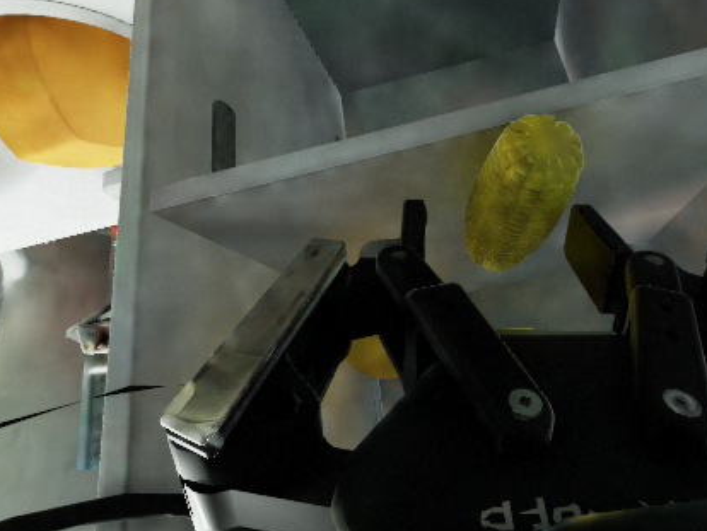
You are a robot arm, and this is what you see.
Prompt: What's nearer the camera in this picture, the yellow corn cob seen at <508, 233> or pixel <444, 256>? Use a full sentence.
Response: Checking the yellow corn cob seen at <508, 233> against pixel <444, 256>, the one with less depth is the yellow corn cob seen at <508, 233>.

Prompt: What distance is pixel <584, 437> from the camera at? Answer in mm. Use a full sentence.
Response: The distance from the camera to pixel <584, 437> is 72 millimeters.

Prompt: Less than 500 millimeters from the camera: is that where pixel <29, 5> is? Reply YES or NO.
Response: YES

